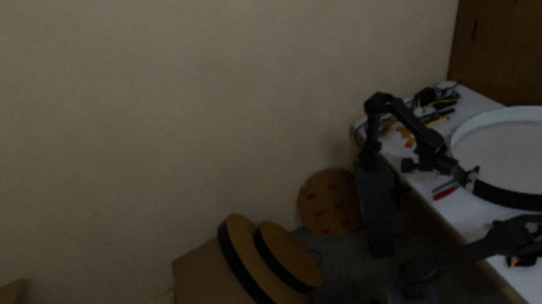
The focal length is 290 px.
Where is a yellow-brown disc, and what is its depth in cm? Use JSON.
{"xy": [281, 249], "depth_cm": 167.2}
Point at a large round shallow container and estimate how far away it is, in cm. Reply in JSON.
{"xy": [507, 153], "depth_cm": 118.7}
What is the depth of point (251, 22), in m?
1.259
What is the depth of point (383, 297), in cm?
167.5
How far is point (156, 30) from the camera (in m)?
1.191
